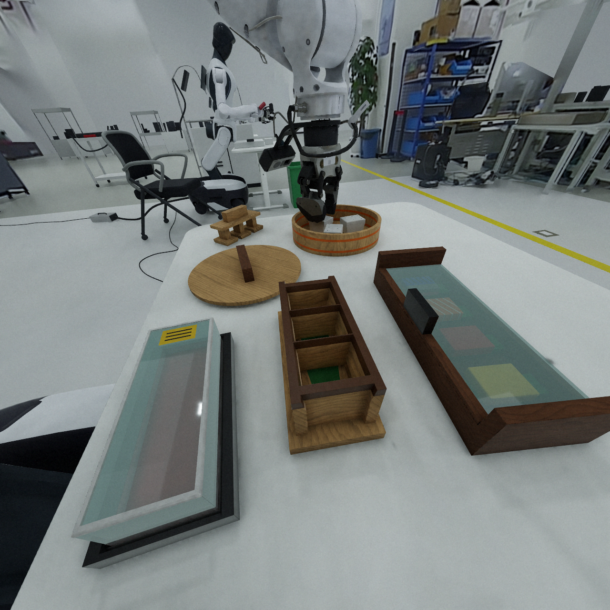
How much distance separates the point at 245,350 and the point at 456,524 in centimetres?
20.8

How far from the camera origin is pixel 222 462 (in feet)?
0.51

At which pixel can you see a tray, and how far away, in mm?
(98, 553), 124 mm

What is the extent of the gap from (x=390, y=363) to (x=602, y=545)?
0.15 m

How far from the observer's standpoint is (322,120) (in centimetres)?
36.1

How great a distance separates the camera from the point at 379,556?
0.425 feet

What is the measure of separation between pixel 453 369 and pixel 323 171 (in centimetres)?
35.6

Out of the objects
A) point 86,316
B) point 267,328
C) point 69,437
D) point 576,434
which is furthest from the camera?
point 86,316

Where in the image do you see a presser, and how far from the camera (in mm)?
(237, 213), 470 mm

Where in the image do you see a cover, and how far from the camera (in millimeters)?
(172, 400), 159 millimeters

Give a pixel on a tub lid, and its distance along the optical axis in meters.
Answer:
[254, 277], 0.347 meters

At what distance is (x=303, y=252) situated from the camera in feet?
1.40

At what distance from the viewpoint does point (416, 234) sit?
0.47m

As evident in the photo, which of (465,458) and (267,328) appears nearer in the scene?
(465,458)

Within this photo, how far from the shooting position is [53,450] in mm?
496

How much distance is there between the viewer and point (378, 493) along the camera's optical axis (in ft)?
0.49

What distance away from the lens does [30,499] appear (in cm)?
41.4

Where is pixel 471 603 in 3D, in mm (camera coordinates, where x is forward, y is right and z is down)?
(116, 84, 150)

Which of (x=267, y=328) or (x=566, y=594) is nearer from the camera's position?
(x=566, y=594)

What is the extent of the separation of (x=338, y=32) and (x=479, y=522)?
1.669ft

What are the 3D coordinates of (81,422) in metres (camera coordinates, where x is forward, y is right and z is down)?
(0.508, -0.492, 0.259)
